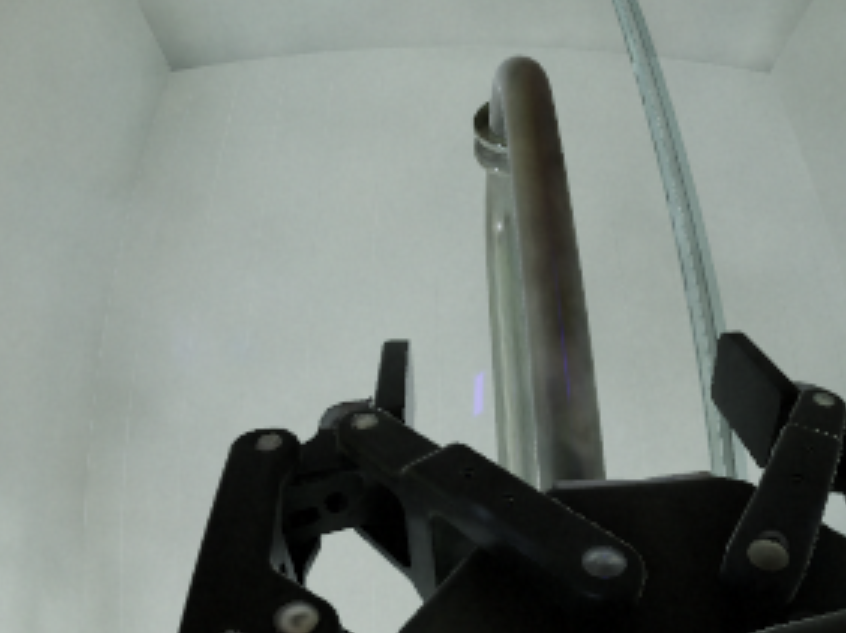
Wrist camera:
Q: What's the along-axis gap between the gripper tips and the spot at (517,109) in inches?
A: 2.1 in forward.
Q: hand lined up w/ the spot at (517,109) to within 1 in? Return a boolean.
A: False
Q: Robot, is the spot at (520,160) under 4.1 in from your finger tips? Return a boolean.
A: True
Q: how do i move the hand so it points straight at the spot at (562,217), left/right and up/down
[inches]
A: Slide 0.1 in right and 1.3 in up.
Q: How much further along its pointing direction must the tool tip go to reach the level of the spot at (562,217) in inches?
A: Approximately 0.8 in.
